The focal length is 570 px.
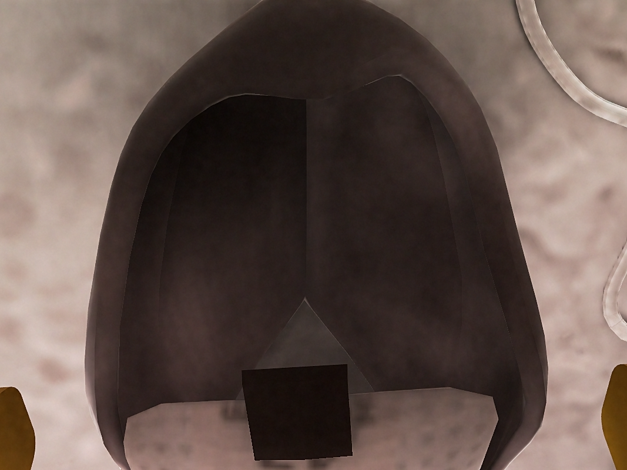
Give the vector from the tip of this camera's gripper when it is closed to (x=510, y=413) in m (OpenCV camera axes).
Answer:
(0.042, 0.013, 0.031)

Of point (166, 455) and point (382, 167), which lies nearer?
point (166, 455)

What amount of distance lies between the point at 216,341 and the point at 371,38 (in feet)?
0.291

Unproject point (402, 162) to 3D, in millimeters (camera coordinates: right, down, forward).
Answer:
(23, -19, 145)

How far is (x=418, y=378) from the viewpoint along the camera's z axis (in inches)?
6.20

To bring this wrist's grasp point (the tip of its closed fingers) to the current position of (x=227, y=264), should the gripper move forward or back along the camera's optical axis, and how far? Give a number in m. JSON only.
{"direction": "forward", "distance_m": 0.056}

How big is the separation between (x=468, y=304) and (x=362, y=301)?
0.032 metres

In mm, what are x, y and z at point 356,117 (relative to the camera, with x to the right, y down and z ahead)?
(11, -31, 152)

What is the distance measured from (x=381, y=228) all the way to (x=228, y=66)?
0.202 feet

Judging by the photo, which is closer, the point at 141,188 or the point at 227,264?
the point at 141,188

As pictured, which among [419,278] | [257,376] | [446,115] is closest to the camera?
[257,376]

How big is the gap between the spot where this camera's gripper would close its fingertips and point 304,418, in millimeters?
19

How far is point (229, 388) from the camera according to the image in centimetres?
16.8

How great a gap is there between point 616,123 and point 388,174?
82mm

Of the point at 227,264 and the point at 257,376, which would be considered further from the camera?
the point at 227,264

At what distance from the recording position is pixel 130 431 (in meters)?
0.091

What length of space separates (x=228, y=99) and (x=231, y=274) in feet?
0.150

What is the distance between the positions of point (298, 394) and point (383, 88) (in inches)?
3.74

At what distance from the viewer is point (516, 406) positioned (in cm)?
12.0

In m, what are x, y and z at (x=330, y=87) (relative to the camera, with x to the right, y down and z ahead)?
(0.003, -0.028, 0.107)

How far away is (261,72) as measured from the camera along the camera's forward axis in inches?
4.24

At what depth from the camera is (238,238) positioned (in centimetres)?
15.1

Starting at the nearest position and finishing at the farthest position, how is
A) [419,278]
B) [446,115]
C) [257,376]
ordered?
[257,376] < [446,115] < [419,278]

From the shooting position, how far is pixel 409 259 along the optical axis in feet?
0.482

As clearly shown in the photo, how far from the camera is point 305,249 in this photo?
17.5 cm

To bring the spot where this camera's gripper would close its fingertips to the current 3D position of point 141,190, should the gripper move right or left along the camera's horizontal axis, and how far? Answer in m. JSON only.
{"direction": "left", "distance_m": 0.038}

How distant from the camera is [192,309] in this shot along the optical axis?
0.480ft
